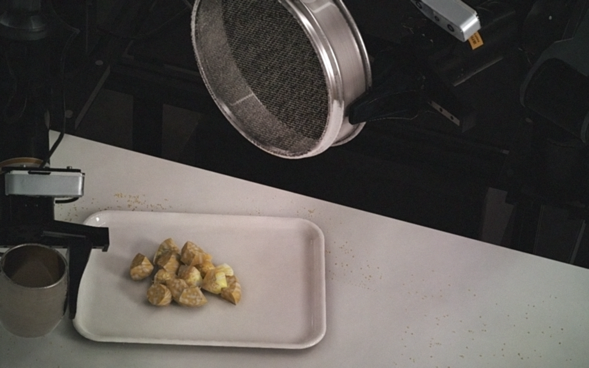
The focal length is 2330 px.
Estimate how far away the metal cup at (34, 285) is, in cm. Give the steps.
Actual span ≈ 9.5 cm
Endpoints: (34, 242), (34, 338)
Apparent span = 338 - 242 = 96 px
Depth = focal length × actual span / apparent span = 2330 × 9.5 / 96 = 230.6 cm
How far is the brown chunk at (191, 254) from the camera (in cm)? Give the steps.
Actual span ≈ 2.9 cm
Endpoints: (181, 248), (203, 263)
Apparent span = √((203 - 181)² + (263 - 248)²) = 27 px
Depth = focal length × actual span / apparent span = 2330 × 2.9 / 27 = 250.3 cm
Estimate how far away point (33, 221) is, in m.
2.325
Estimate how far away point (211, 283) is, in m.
2.424
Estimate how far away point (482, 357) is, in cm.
239.9
